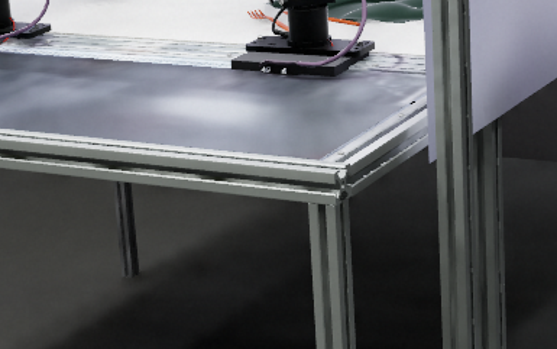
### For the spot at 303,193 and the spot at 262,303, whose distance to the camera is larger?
The spot at 262,303

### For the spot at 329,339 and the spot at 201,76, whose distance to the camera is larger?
The spot at 201,76

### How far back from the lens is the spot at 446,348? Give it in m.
2.71 m

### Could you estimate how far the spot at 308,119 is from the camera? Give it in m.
2.66 m

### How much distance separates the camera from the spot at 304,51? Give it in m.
2.95 m

